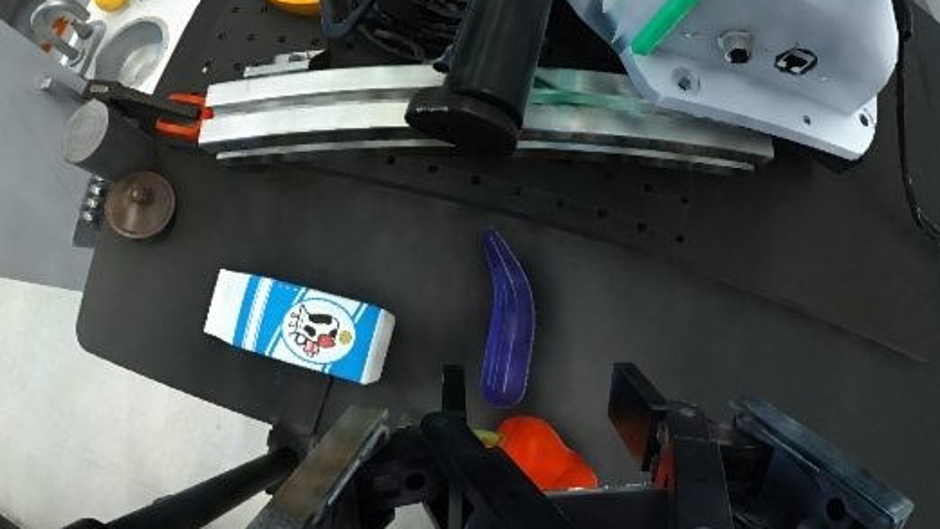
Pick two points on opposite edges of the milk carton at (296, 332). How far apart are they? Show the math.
Actual size ~ 3.9 cm
Endpoints: (289, 362), (309, 288)
Apparent size = sqrt((309 - 289)**2 + (362 - 288)**2) = 77 px
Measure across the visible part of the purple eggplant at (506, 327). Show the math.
Actual size ~ 8.5 cm
Endpoints: (506, 407), (508, 247)
Apparent size = sqrt((508 - 506)**2 + (407 - 247)**2) = 160 px
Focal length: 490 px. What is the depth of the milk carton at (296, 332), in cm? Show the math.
Depth = focal length * actual size / apparent size = 490 * 3.9 / 77 = 24.8 cm
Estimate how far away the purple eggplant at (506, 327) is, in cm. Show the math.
Depth = focal length * actual size / apparent size = 490 * 8.5 / 160 = 26.0 cm
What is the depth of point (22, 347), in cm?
106.7
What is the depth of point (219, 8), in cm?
30.2
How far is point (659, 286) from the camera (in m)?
0.276
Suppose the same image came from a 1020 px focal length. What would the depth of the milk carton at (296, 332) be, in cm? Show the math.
Depth = focal length * actual size / apparent size = 1020 * 3.9 / 77 = 51.7 cm
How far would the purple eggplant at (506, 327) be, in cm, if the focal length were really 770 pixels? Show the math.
Depth = focal length * actual size / apparent size = 770 * 8.5 / 160 = 40.9 cm
